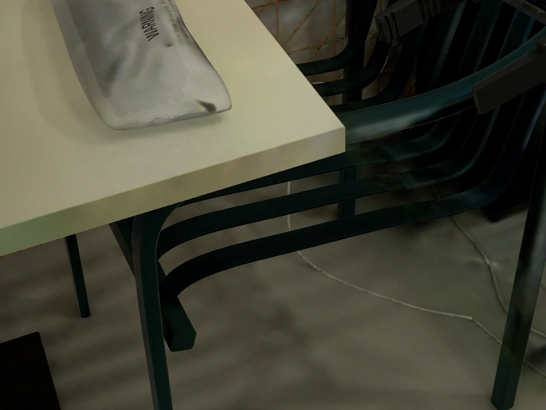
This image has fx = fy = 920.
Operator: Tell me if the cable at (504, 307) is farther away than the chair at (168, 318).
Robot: yes
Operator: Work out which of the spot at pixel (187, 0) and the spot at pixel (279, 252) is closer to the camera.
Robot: the spot at pixel (187, 0)
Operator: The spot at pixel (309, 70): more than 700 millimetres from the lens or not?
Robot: yes
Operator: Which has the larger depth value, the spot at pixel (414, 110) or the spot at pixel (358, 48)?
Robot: the spot at pixel (358, 48)
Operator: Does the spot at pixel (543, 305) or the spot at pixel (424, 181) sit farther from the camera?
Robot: the spot at pixel (543, 305)
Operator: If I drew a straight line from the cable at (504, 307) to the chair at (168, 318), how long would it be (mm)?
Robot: approximately 726 millimetres
